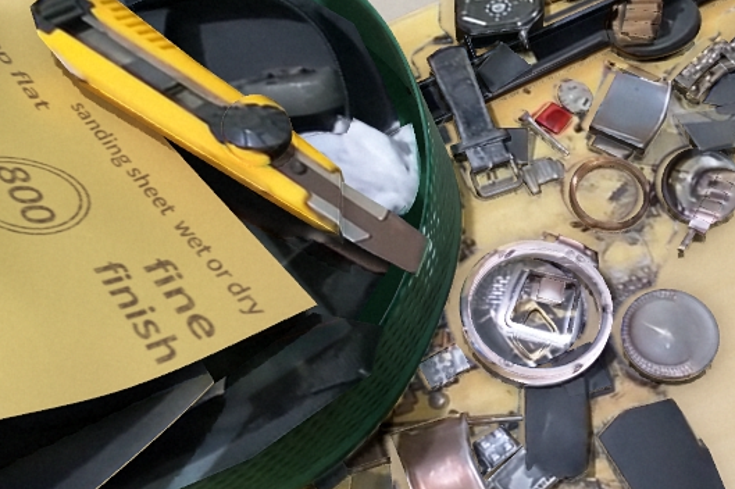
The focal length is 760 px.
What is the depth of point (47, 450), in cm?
22.8
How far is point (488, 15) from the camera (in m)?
0.373
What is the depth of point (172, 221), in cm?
27.5
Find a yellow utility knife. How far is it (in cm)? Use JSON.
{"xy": [160, 100], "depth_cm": 29.0}
